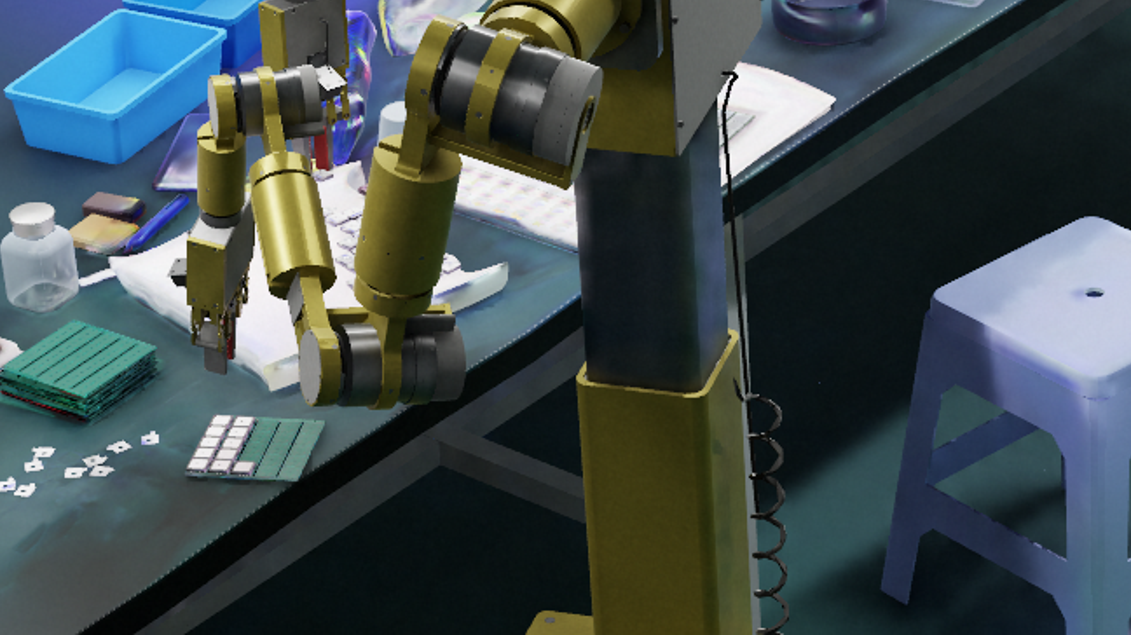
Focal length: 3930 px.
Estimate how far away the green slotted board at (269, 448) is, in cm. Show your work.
True size ≈ 12.0 cm
Opposite edges: (197, 445), (312, 451)
Size in pixels = √((312 - 197)² + (451 - 445)²) = 115 px
Distance from the camera = focal length · true size / size in pixels = 3930 · 12.0 / 115 = 410.1 cm
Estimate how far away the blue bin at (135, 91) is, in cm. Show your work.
True size ≈ 26.6 cm
Opposite edges: (33, 146), (205, 25)
Size in pixels = √((205 - 33)² + (146 - 25)²) = 210 px
Distance from the camera = focal length · true size / size in pixels = 3930 · 26.6 / 210 = 497.8 cm
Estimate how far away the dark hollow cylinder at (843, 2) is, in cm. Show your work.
True size ≈ 14.1 cm
Opposite edges: (771, 2), (886, 2)
Size in pixels = 886 - 771 = 115 px
Distance from the camera = focal length · true size / size in pixels = 3930 · 14.1 / 115 = 481.9 cm
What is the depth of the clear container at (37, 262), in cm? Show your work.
True size ≈ 12.2 cm
Opposite edges: (30, 202), (46, 312)
Size in pixels = √((46 - 30)² + (312 - 202)²) = 111 px
Distance from the camera = focal length · true size / size in pixels = 3930 · 12.2 / 111 = 431.9 cm
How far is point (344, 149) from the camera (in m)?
4.60
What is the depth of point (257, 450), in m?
4.06
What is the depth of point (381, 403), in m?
3.69
